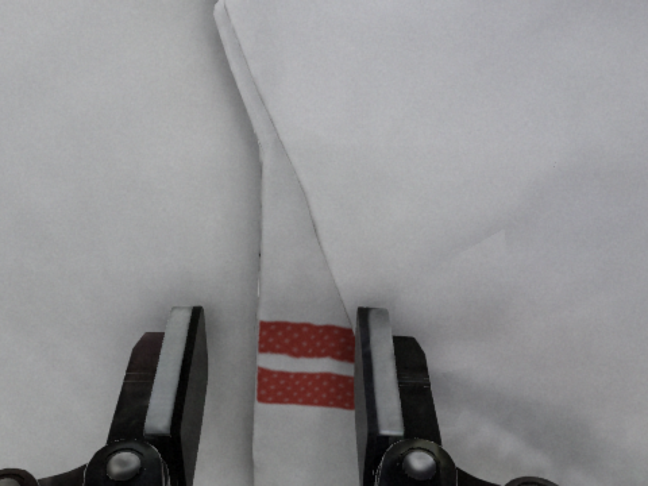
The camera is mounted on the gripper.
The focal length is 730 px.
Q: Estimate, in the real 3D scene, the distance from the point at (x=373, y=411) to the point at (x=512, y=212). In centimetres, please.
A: Somewhere around 4.6 centimetres.
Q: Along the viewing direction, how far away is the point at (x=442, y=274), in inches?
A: It's 5.9 inches away.
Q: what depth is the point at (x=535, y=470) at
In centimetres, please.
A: That's 17.6 centimetres.
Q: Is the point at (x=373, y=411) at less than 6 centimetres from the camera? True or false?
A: False
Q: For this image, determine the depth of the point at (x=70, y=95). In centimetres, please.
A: It's about 13.4 centimetres away.
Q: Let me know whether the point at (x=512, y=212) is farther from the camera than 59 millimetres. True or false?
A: True
